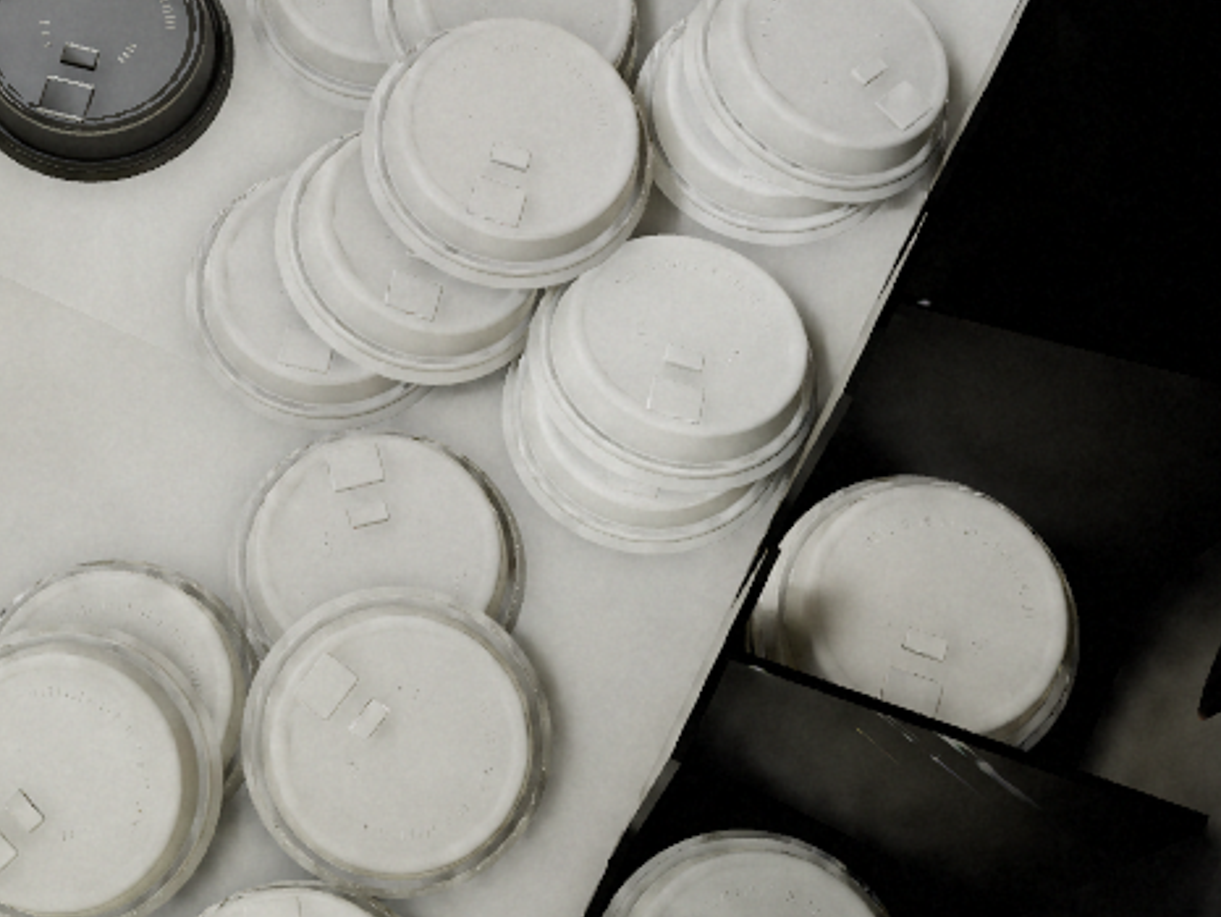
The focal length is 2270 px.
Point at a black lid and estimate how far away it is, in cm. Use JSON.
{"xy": [40, 72], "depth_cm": 68.0}
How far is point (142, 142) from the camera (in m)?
0.683
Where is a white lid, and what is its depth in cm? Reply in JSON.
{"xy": [444, 530], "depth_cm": 63.2}
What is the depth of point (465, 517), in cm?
63.3
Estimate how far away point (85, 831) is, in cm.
59.8
